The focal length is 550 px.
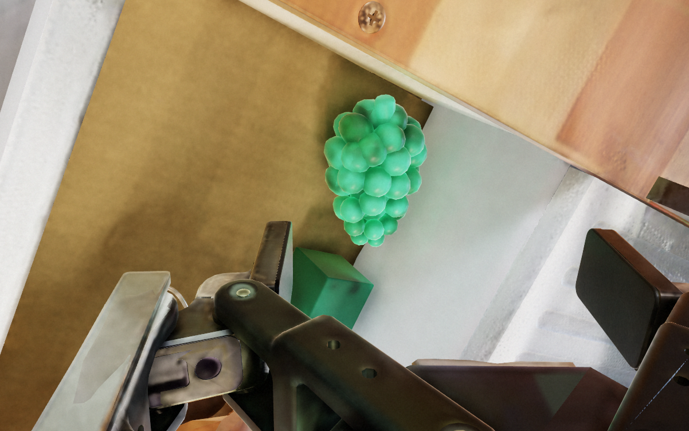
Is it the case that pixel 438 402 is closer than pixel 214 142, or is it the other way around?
pixel 438 402

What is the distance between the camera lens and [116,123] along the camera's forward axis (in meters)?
0.20

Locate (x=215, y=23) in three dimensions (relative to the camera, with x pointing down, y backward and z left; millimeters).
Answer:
(-68, -197, 46)

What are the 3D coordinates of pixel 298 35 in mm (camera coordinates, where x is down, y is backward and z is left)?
(-70, -214, 18)

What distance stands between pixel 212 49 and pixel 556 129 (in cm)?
12.1

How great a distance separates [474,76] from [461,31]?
1.3 centimetres

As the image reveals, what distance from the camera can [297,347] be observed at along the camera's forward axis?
0.09 meters

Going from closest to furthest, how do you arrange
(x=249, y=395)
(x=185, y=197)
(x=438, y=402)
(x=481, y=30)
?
(x=438, y=402), (x=249, y=395), (x=481, y=30), (x=185, y=197)

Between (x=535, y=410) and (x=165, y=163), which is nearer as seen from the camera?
(x=535, y=410)

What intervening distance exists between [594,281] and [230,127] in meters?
0.14

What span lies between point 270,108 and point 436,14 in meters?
0.10

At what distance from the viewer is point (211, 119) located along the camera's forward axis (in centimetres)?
21.0

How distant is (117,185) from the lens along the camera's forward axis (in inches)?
8.01

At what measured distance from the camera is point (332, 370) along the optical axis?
8.5cm

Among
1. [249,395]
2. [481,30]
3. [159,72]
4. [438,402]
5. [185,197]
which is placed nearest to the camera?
[438,402]

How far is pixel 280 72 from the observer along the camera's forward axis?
216 mm

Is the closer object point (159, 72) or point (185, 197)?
point (159, 72)

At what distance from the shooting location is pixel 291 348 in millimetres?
91

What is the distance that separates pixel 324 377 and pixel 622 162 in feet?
0.49

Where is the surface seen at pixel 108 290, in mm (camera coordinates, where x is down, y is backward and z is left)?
(30, -219, 95)

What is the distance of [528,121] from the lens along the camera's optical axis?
161 mm

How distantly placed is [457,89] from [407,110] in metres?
0.12

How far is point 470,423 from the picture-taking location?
0.08 metres
